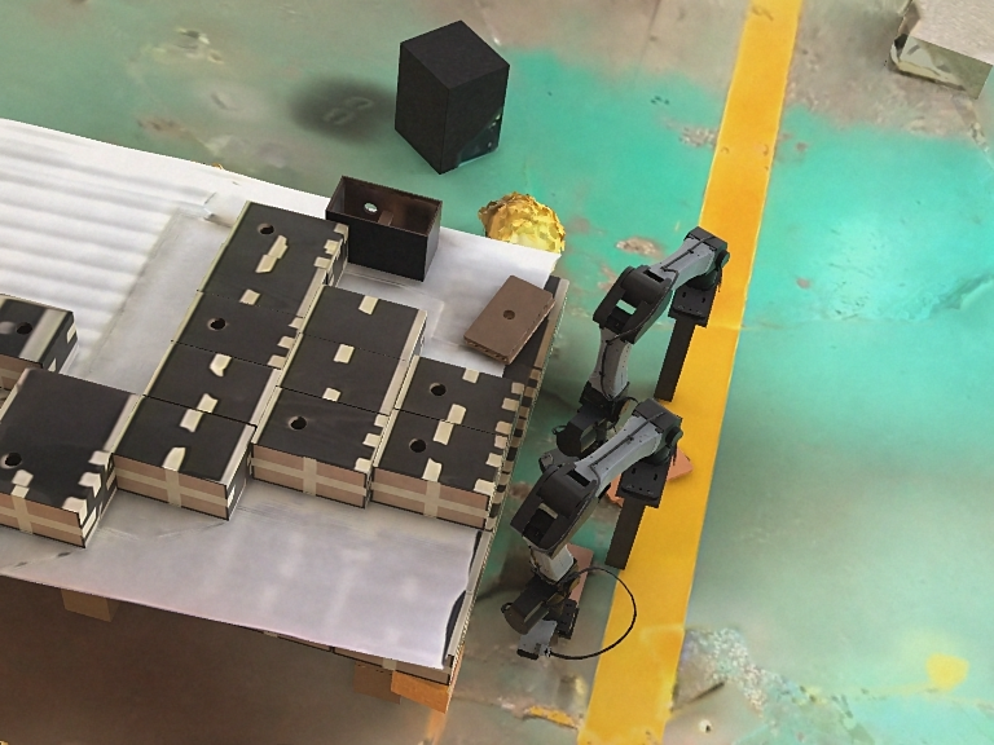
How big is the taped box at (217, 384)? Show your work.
Physical span: about 21.6 cm
Edge pixels: (158, 366), (269, 401)
Span in pixels = sqrt((269 - 158)^2 + (401 - 366)^2) = 116 px
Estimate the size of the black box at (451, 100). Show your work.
Physical span: about 36.5 cm
Edge pixels: (446, 171), (457, 20)
Span in pixels = sqrt((457 - 446)^2 + (171 - 20)^2) = 151 px
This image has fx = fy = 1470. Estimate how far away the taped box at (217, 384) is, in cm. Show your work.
Depth = focal length * physical span / span in pixels = 1470 * 21.6 / 116 = 273.7 cm
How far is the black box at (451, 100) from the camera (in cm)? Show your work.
Depth = focal length * physical span / span in pixels = 1470 * 36.5 / 151 = 355.3 cm
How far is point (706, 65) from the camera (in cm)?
400.5
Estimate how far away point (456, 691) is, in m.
2.721
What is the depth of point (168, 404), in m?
2.616
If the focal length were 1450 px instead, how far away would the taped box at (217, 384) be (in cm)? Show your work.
Depth = focal length * physical span / span in pixels = 1450 * 21.6 / 116 = 270.0 cm
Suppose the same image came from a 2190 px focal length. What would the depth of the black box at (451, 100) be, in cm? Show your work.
Depth = focal length * physical span / span in pixels = 2190 * 36.5 / 151 = 529.4 cm
